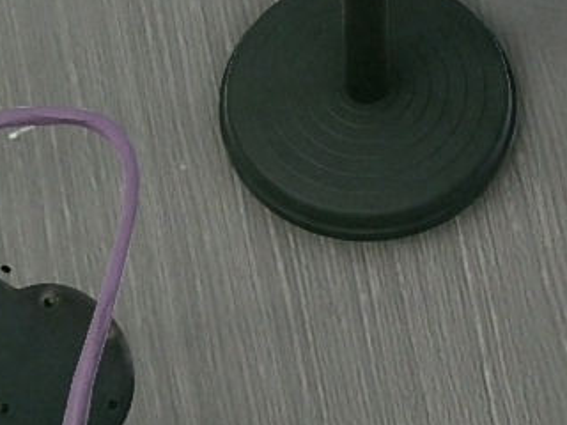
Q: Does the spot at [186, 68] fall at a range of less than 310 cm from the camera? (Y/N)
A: Y
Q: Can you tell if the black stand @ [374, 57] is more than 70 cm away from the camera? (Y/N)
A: Y
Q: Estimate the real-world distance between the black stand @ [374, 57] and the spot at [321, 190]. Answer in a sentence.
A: That's roughly 5 cm.
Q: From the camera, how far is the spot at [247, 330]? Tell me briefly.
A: Around 163 cm.
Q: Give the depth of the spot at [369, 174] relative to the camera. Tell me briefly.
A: Around 164 cm.
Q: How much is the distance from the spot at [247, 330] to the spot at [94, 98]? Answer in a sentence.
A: The distance is about 11 cm.
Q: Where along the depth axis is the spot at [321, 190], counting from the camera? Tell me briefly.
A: Roughly 164 cm from the viewpoint.
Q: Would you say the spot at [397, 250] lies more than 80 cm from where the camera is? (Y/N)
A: Y
